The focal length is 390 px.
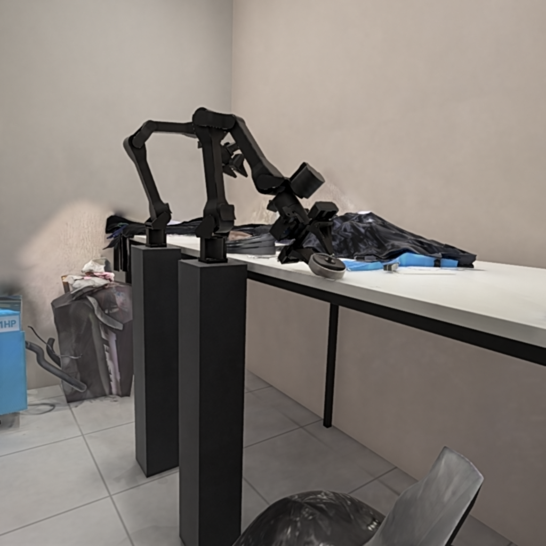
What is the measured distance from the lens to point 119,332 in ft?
6.413

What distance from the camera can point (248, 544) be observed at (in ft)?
2.010

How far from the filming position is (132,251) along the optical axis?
144.3 centimetres

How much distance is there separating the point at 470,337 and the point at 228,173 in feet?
4.003

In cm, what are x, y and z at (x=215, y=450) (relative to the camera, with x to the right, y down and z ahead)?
(-16.0, 49.3, 108.4)

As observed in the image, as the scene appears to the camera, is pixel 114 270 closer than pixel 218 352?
No

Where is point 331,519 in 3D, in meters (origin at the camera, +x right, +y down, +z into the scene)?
(0.085, 0.357, 0.564)

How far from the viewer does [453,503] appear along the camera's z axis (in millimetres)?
410

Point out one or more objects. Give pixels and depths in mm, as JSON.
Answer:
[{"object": "tape roll", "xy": [327, 266], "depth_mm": 830}]

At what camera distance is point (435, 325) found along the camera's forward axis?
2.259 feet

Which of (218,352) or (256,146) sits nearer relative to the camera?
(256,146)

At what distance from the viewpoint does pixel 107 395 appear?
211.0 cm

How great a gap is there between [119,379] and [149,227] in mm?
1036

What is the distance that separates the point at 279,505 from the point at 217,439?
46.9 centimetres

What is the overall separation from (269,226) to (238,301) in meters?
0.956

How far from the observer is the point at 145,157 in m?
1.349

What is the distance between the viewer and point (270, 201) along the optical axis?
0.955 meters

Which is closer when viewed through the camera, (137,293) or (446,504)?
(446,504)
